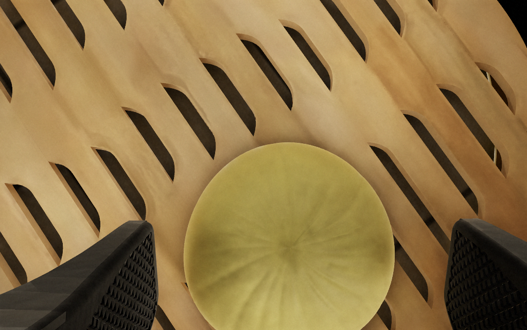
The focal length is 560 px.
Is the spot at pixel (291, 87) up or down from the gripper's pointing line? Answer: up
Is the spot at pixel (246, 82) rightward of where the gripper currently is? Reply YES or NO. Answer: NO
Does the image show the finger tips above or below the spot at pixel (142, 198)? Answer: below
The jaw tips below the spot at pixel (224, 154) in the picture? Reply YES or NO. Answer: YES
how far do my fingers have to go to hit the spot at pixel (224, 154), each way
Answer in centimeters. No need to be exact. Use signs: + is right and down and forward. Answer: -2, -1, +4
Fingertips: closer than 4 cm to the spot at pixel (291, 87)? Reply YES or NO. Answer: NO
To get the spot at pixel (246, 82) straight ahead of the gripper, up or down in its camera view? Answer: up
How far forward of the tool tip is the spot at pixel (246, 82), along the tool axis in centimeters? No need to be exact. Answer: 5
